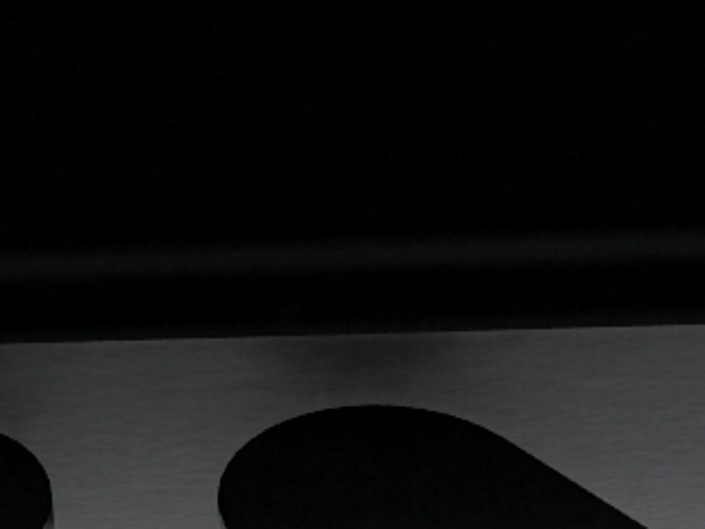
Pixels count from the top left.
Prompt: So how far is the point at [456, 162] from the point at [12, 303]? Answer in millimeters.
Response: ~29 mm

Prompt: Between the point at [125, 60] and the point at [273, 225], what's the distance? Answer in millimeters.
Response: Just about 15 mm.

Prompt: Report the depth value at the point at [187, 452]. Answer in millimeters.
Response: It's 129 mm away.

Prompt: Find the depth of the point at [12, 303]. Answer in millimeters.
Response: The point at [12, 303] sits about 98 mm away.

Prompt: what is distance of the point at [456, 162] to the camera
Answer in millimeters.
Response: That's 103 mm.

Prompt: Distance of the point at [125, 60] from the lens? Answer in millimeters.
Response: Roughly 104 mm from the viewpoint.

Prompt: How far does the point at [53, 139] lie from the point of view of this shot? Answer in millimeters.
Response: The depth is 101 mm.

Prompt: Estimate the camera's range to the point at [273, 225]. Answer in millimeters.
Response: The point at [273, 225] sits about 101 mm away.

